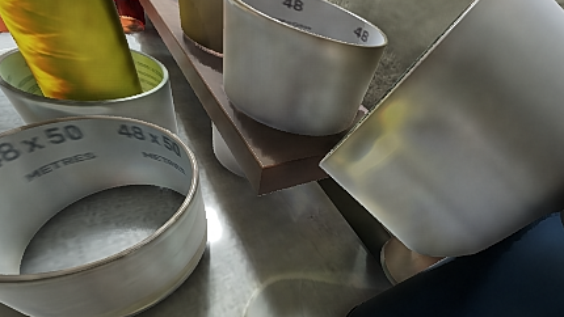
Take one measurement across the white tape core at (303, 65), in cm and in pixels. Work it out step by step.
Actual size ≈ 7.2 cm
Edge pixels: (223, 31), (365, 92)
Size in pixels = sqrt((365 - 223)^2 + (92 - 31)^2) = 155 px
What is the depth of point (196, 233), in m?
0.113
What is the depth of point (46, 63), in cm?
11.7
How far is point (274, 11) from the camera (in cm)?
14.1
